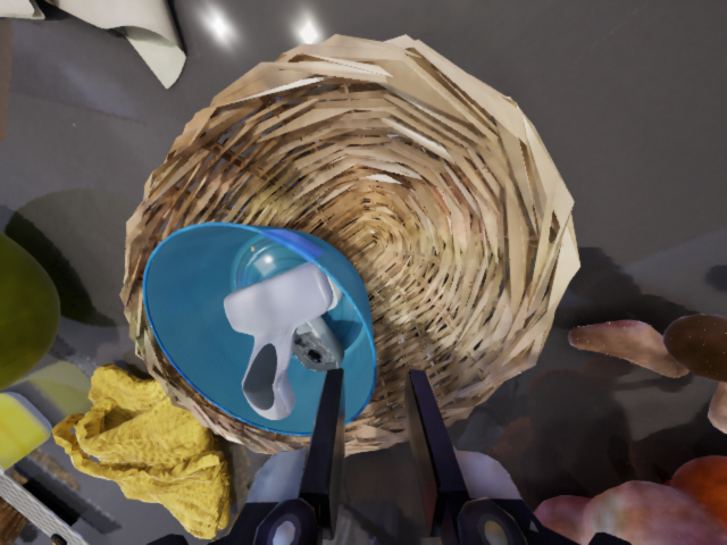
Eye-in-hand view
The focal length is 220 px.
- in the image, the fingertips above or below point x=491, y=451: above
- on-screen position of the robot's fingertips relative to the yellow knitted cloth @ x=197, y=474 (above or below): above
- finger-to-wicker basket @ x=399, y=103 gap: 0.102 m
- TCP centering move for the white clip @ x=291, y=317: 0.041 m to the left; 0.013 m up
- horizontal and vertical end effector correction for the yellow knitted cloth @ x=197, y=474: 0.176 m to the left; 0.201 m down
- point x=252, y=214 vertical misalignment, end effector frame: 0.062 m up
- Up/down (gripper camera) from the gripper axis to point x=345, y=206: up
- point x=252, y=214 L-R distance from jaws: 0.065 m to the left
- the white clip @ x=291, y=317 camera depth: 0.112 m
